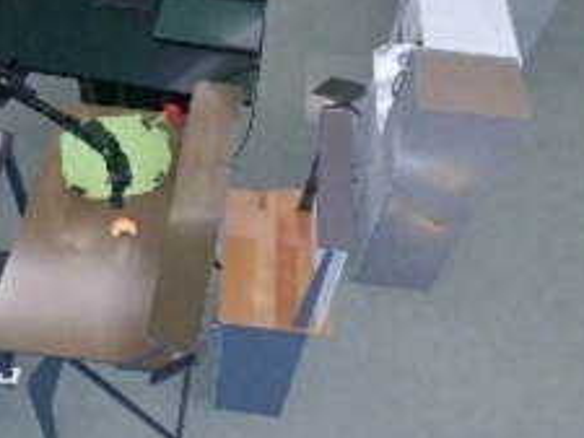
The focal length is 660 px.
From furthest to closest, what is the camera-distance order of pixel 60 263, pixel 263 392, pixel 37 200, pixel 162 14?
1. pixel 162 14
2. pixel 263 392
3. pixel 37 200
4. pixel 60 263

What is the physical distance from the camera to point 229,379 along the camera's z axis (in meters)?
1.92

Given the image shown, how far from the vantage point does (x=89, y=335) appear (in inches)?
56.42

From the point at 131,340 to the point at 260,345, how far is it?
0.42 meters

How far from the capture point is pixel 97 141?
142.1 cm

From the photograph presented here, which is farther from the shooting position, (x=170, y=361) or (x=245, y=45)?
(x=245, y=45)

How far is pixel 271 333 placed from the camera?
66.40 inches

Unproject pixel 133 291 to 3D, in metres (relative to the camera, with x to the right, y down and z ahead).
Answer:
(-0.374, 0.172, 1.521)

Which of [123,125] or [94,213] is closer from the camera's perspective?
[94,213]

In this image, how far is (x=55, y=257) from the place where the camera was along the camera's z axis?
1.55 m

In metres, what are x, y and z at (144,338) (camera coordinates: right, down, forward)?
(-0.334, 0.271, 1.450)

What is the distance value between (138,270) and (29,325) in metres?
0.29

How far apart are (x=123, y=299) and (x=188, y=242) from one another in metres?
0.21

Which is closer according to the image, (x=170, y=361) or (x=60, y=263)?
(x=170, y=361)

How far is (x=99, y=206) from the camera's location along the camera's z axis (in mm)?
1664

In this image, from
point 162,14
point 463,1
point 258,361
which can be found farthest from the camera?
point 162,14

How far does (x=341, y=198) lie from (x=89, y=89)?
1.10m

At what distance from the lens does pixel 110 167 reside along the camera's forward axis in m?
1.46

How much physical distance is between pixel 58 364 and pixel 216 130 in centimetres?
70.9

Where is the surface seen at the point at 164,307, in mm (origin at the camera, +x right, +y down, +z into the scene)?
(-268, 187, 1363)

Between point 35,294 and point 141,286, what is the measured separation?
251 mm

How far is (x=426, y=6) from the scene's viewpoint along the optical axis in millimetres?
2099

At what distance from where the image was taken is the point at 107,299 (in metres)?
1.50
